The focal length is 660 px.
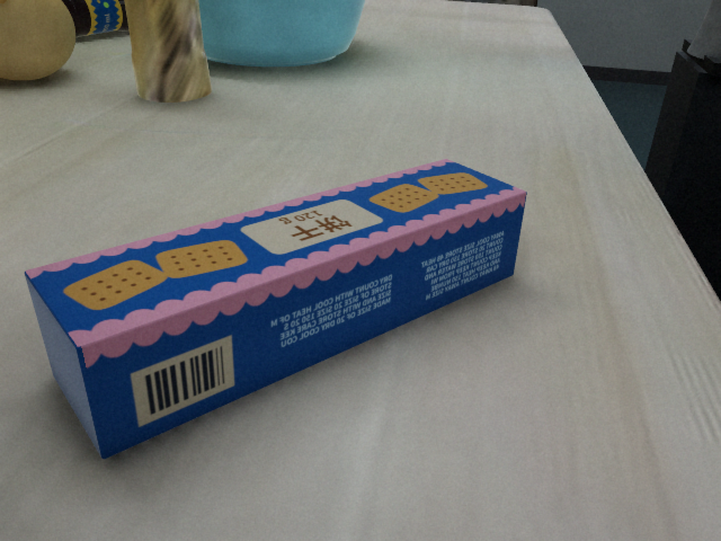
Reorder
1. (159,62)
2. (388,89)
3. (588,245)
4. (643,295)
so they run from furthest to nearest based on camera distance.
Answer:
(388,89) > (159,62) > (588,245) > (643,295)

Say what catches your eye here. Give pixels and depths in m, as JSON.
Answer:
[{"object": "bottle", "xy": [176, 73], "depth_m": 0.571}]

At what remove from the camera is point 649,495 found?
0.695ft

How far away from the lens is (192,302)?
21.5 centimetres

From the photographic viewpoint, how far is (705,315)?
0.309 m

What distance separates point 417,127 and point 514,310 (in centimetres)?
28.1

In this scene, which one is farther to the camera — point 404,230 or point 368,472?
point 404,230

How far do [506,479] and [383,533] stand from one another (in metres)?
0.047

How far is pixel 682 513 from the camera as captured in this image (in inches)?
8.11

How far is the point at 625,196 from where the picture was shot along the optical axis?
43.5cm

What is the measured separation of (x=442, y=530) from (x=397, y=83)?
21.83 inches

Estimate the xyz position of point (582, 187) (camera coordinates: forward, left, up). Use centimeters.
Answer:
(44.6, -15.1, 5.6)

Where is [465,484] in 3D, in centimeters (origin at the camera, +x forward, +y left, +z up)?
(21.3, -3.4, -6.9)

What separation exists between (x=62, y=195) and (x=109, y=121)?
0.504ft

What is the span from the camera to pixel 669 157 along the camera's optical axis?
2.891 feet

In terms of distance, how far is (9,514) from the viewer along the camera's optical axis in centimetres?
19.5

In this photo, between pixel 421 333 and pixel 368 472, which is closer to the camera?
pixel 368 472

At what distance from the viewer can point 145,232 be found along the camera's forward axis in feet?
1.181
